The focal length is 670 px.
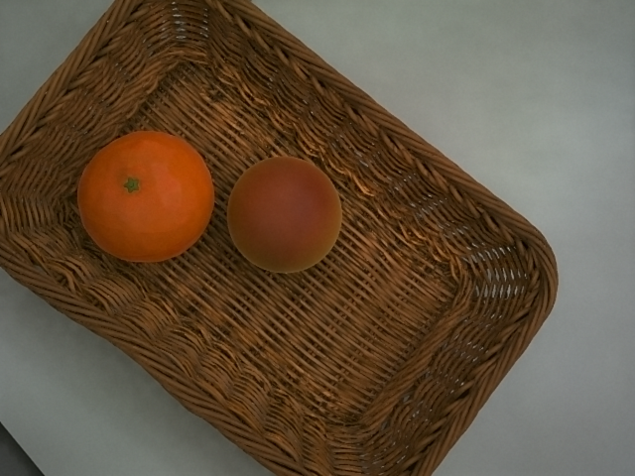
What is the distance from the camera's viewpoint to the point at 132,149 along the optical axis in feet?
1.161

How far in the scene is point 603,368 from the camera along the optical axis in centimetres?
44.8

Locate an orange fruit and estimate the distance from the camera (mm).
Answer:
(119, 209), 347 mm

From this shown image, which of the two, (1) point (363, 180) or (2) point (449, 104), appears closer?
(1) point (363, 180)

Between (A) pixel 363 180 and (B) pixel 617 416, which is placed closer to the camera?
(A) pixel 363 180

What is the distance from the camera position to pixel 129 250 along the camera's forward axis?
358 mm

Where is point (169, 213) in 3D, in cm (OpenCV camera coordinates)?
(-7.8, -1.3, 35.0)

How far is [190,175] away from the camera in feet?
1.177

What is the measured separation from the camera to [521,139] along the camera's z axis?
455 millimetres

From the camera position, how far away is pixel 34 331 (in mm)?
415

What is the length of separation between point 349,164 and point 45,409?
24.1cm

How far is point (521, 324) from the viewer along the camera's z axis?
0.378 meters

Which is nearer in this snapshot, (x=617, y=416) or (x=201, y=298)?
(x=201, y=298)

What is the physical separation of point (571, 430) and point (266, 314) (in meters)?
0.217

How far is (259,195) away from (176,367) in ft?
0.337

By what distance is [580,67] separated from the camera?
0.463 metres

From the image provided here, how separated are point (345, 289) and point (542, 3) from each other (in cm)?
24.3

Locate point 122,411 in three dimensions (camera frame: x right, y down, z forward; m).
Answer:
(-0.121, 0.108, 0.416)
